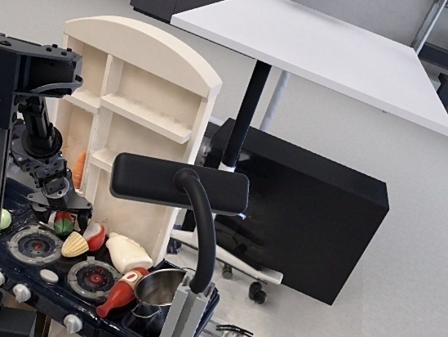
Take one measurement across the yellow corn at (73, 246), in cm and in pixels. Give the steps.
True span ≈ 4.1 cm
Edges: (64, 256), (83, 237)
Apparent span = sqrt((83 - 64)^2 + (256 - 237)^2) = 27 px
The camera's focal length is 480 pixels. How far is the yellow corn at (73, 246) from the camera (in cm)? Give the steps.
Depth = focal length * true span / apparent span = 480 * 4.1 / 27 = 72.9 cm
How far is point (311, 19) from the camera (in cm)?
205.5
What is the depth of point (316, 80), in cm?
125.7
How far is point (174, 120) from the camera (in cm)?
68.1
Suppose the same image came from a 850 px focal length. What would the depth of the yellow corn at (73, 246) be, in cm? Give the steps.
Depth = focal length * true span / apparent span = 850 * 4.1 / 27 = 129.1 cm
